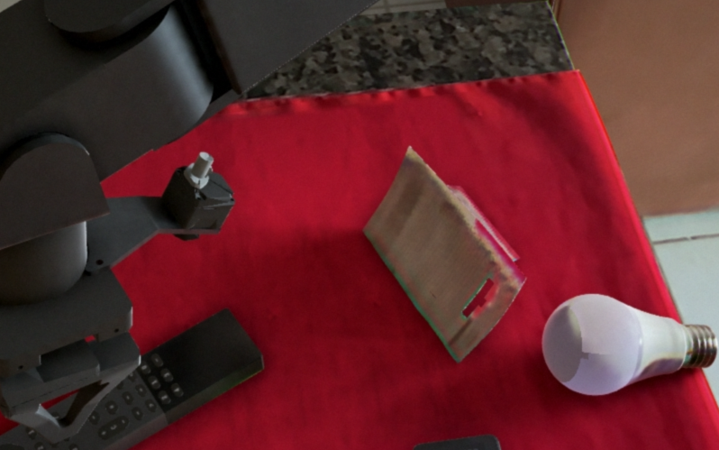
Depth of the white light bulb at 626,335 from the viewer? approx. 606 mm
Please report the distance between the lens and the point at 362,243. approx. 713 mm
Let me know the depth of the point at 501,117. approx. 785 mm
how far between the point at 78,437 and the point at 128,138 approx. 239 mm
how far apart the white light bulb at 626,335 and the point at 362,243 approx. 188 mm
